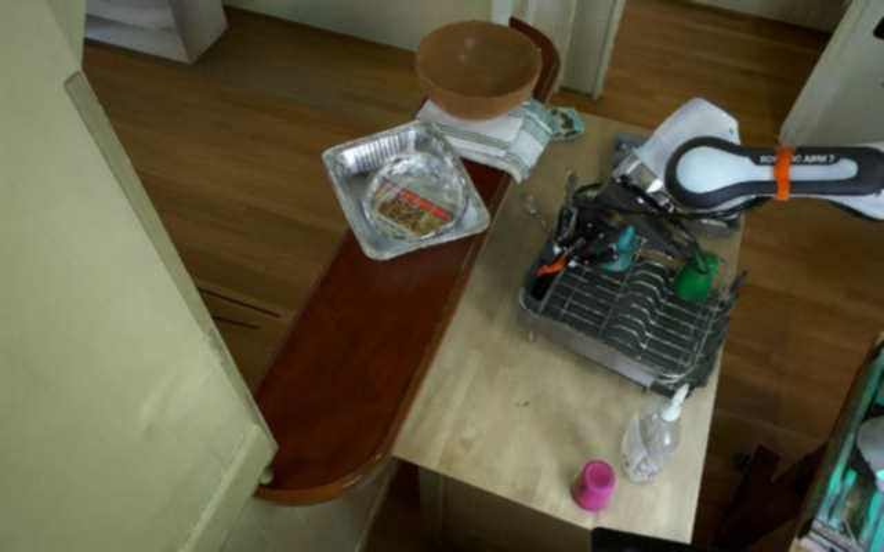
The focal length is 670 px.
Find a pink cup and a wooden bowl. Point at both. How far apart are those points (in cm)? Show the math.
Pink cup: pixel (596, 496), depth ~ 116.1 cm
Wooden bowl: pixel (464, 55), depth ~ 160.2 cm
Offset in the image plane ~ 92.9 cm
Depth offset = 160.2 - 116.1 = 44.1 cm
Straight-line distance = sqrt(offset in the image plane**2 + depth offset**2) = sqrt(92.9**2 + 44.1**2) = 102.8 cm
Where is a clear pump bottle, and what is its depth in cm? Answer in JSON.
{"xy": [649, 447], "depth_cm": 111.3}
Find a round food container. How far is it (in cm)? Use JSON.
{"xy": [433, 199], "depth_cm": 138.1}
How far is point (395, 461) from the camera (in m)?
2.11
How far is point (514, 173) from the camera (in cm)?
146.6
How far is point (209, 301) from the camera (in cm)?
253.4
